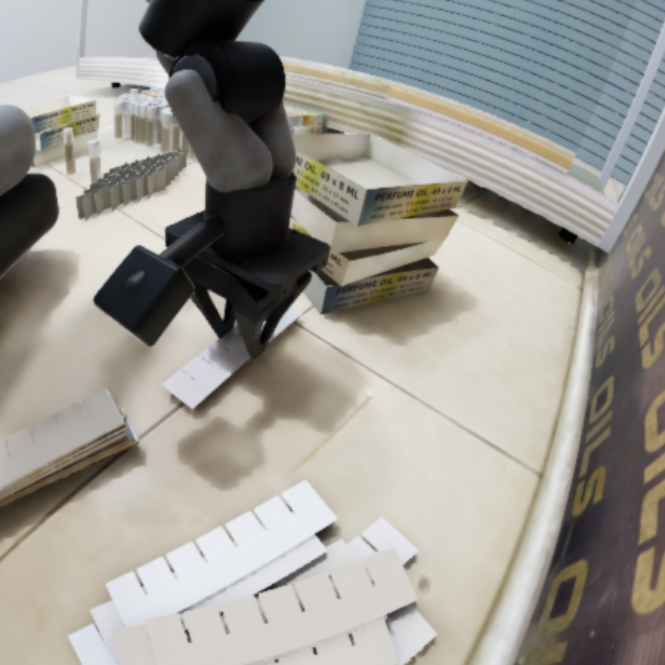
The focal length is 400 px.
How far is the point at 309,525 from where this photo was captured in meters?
0.218

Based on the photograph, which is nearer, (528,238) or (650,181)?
(650,181)

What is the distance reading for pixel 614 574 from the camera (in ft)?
0.452

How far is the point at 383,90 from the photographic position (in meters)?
0.641

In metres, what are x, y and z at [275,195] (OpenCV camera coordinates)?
(-0.033, -0.079, 0.221)

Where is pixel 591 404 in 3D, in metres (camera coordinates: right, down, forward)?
(0.245, 0.066, 0.318)

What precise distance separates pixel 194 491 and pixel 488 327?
1.122ft

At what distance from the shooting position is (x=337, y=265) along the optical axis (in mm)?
355

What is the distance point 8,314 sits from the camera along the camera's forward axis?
30.9 cm

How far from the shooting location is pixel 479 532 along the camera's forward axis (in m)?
0.240

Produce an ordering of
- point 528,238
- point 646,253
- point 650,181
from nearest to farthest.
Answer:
point 646,253, point 650,181, point 528,238

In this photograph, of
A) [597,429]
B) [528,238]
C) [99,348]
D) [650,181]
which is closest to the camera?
[597,429]

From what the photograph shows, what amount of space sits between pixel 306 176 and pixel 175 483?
10.77 inches

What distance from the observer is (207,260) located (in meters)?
0.242

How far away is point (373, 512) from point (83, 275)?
366 millimetres

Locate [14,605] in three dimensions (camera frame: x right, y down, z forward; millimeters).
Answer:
(-195, 156, 144)

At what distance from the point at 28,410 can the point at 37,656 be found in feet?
0.592

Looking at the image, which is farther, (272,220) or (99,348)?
(99,348)

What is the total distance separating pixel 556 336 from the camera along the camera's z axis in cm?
43.9

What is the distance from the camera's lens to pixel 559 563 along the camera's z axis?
198 millimetres

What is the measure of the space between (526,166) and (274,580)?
2.202 ft

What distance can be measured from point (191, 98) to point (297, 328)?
226 millimetres

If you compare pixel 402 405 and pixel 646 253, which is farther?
pixel 646 253
